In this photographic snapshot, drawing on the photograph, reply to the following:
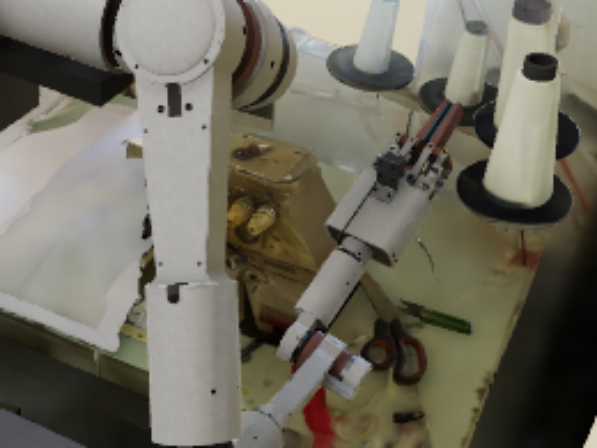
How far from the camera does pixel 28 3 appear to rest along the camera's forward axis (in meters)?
0.81

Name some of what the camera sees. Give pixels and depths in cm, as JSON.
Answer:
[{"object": "white thread cone", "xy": [382, 42], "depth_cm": 142.0}, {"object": "thread stand", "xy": [559, 203], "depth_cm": 117.4}, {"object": "green thread snips", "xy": [423, 315], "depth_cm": 140.2}]

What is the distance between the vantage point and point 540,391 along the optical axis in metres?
1.82

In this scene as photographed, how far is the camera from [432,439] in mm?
1235

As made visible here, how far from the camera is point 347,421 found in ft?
4.08

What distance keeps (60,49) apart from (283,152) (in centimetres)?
51.4

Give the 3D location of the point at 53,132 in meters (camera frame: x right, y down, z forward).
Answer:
(-0.393, -0.147, 1.664)

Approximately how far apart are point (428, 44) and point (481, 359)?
49.7 cm

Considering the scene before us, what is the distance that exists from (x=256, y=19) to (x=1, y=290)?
653 millimetres

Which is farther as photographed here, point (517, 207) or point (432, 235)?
point (432, 235)

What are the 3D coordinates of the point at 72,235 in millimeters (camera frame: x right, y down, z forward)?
(-288, 15, 1315)

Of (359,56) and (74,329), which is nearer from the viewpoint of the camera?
(74,329)

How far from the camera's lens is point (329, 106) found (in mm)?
1673

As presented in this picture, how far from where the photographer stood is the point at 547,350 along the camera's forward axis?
1763 millimetres

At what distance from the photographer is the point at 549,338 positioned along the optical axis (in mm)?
1748

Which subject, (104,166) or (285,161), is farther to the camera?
(104,166)

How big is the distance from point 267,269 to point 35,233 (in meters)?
0.30

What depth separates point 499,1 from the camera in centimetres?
147.5
